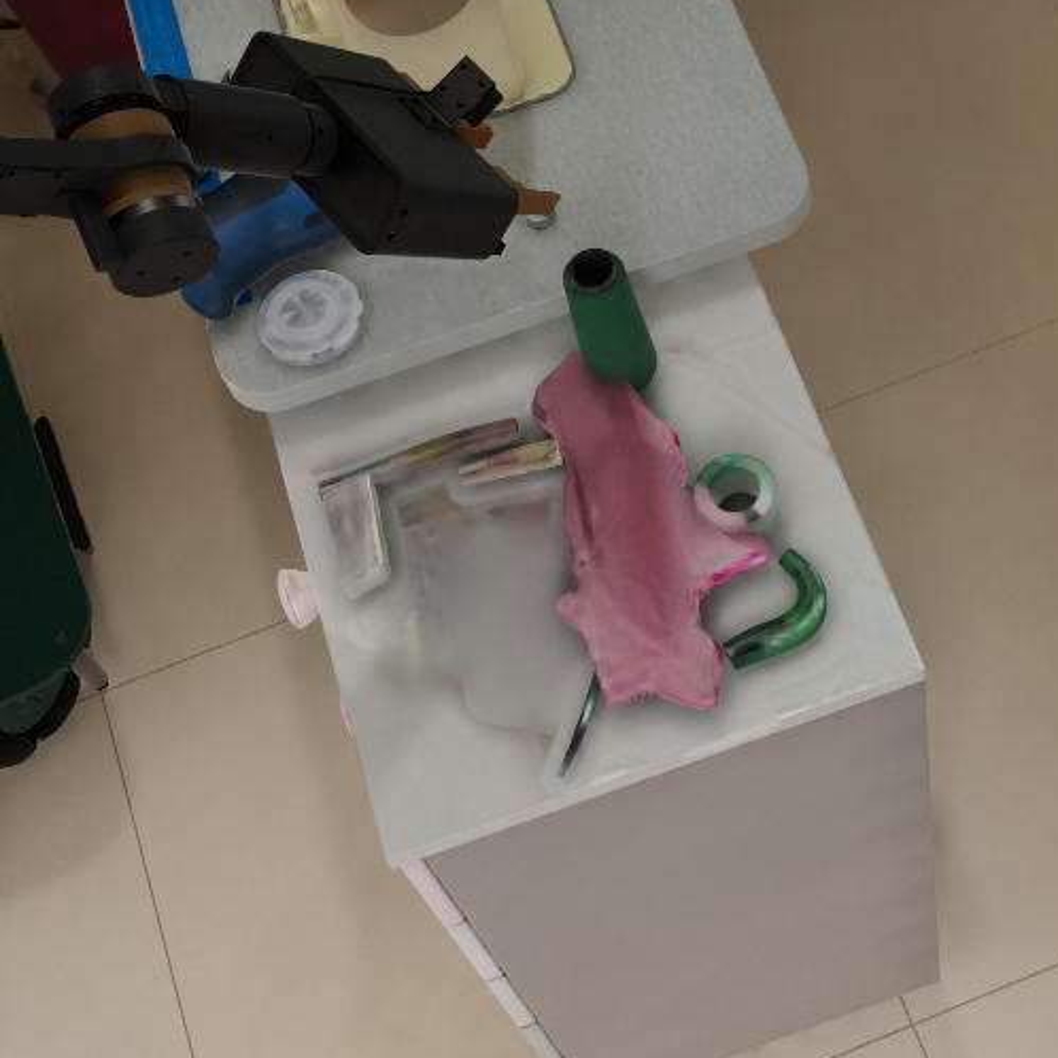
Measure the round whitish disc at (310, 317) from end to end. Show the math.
Actual span ≈ 6.8 cm
Endpoints: (274, 354), (348, 280)
Apparent span = √((348 - 274)² + (354 - 280)²) = 105 px
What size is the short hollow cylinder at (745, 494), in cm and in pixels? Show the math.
Actual span ≈ 5.2 cm
Endpoints: (694, 484), (779, 501)
Apparent span = √((779 - 694)² + (501 - 484)²) = 87 px
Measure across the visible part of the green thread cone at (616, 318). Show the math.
Actual span ≈ 4.3 cm
Endpoints: (576, 333), (641, 309)
Apparent span = √((641 - 576)² + (333 - 309)²) = 69 px
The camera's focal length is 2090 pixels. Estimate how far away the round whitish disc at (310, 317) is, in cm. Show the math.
Depth = focal length · actual span / apparent span = 2090 · 6.8 / 105 = 135.4 cm
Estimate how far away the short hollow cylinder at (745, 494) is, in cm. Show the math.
Depth = focal length · actual span / apparent span = 2090 · 5.2 / 87 = 124.9 cm
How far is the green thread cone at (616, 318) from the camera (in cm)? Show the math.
Depth = focal length · actual span / apparent span = 2090 · 4.3 / 69 = 130.2 cm
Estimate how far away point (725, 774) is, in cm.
124.7
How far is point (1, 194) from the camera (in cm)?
89.6
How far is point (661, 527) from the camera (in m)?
1.247
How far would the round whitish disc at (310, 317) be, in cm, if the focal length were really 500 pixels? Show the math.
Depth = focal length · actual span / apparent span = 500 · 6.8 / 105 = 32.4 cm
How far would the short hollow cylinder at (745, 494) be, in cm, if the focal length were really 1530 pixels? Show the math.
Depth = focal length · actual span / apparent span = 1530 · 5.2 / 87 = 91.4 cm
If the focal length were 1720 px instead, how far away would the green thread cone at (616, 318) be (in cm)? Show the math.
Depth = focal length · actual span / apparent span = 1720 · 4.3 / 69 = 107.2 cm
